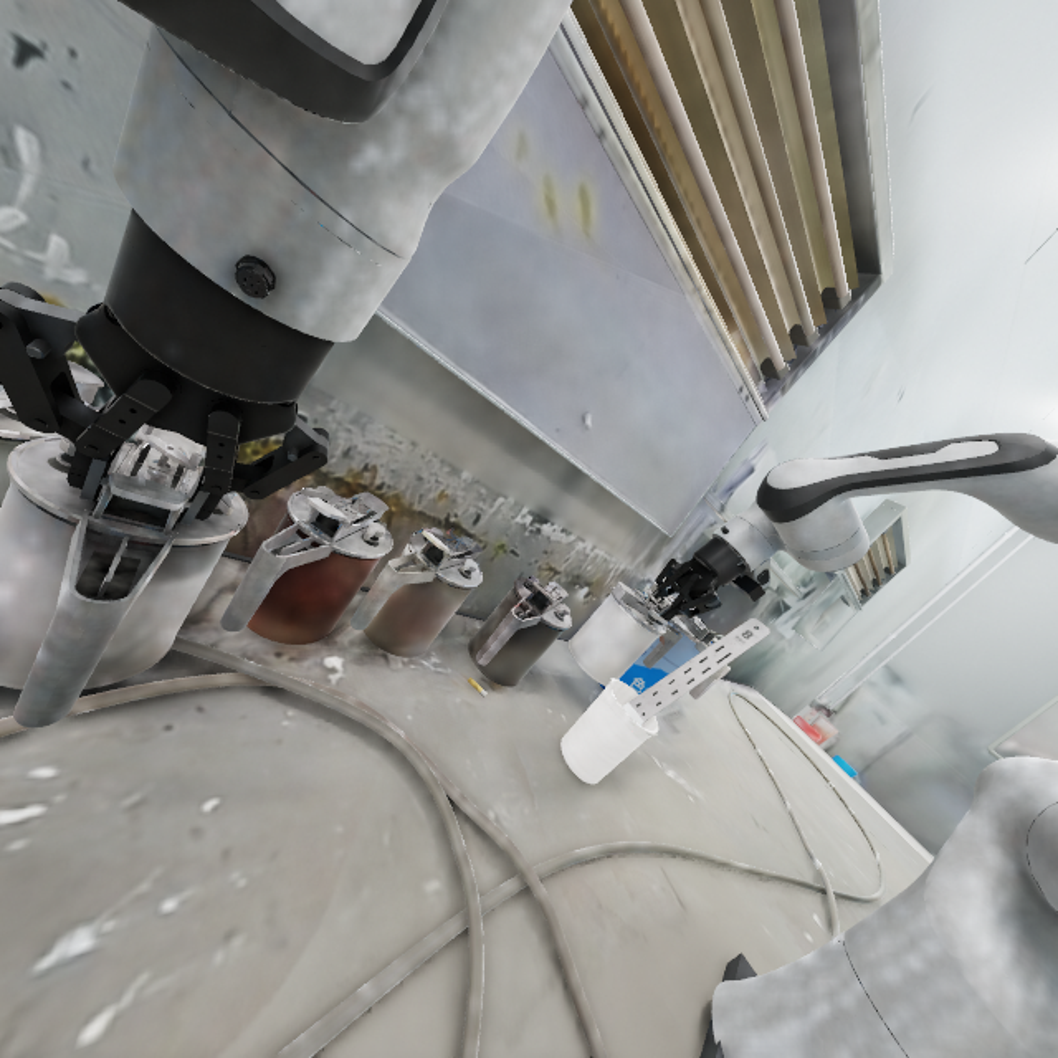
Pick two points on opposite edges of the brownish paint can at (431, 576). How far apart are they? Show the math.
Real span ≈ 17.8 cm
Edges: (376, 644), (463, 537)
Span in pixels = √((463 − 376)² + (644 − 537)²) = 138 px
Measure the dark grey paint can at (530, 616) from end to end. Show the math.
Real span ≈ 18.0 cm
Edges: (481, 671), (559, 585)
Span in pixels = √((559 − 481)² + (671 − 585)²) = 116 px
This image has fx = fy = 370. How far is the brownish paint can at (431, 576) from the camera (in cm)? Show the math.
Distance from the camera = focal length × real span ÷ span in pixels = 370 × 17.8 ÷ 138 = 47.7 cm
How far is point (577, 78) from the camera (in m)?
0.30
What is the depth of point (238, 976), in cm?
21.3
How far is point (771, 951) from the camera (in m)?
0.49
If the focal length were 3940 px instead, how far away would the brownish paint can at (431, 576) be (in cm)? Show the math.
Distance from the camera = focal length × real span ÷ span in pixels = 3940 × 17.8 ÷ 138 = 508.2 cm
